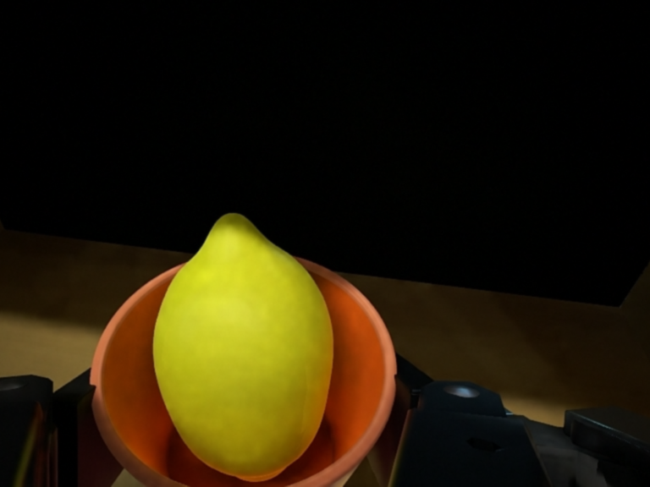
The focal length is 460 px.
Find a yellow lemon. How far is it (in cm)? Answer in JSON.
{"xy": [239, 394], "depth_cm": 8.0}
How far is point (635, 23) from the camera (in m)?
0.137
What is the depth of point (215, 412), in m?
0.082
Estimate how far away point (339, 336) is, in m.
0.107
